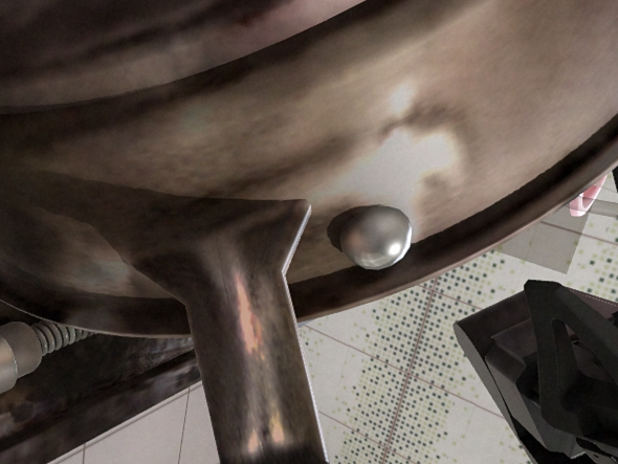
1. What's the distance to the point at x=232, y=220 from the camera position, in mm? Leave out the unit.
96
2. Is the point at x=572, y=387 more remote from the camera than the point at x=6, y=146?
Yes
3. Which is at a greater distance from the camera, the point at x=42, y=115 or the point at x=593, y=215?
point at x=593, y=215
